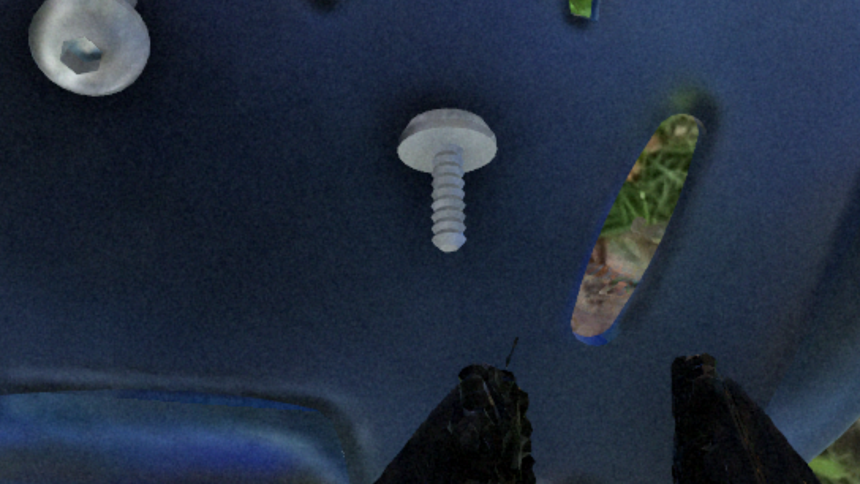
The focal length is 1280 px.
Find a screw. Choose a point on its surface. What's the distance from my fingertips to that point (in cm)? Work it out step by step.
Where the fingertips would meet: pixel (596, 435), depth ~ 9.9 cm
Screw: pixel (109, 35), depth ~ 12.3 cm
Ahead = object depth - fingertip depth = 12.3 - 9.9 = 2.4 cm
Right of the fingertips ~ -4.7 cm
Down from the fingertips ~ -3.2 cm
Distance = sqrt(ahead**2 + right**2 + down**2) = sqrt(2.4**2 + (-4.7)**2 + (-3.2)**2) = 6.2 cm
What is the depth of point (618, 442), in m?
0.170
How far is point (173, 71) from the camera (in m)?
0.142
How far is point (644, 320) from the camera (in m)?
0.167
